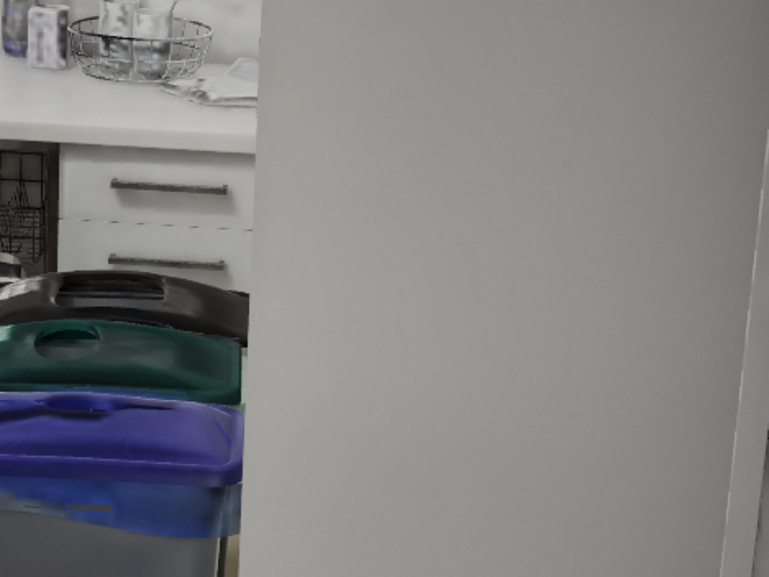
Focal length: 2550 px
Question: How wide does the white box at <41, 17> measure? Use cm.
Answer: 9 centimetres

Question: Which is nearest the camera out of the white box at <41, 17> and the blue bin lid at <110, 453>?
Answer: the blue bin lid

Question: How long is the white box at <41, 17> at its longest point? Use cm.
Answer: 14 centimetres

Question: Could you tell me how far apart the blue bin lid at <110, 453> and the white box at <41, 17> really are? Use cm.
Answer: 178 centimetres

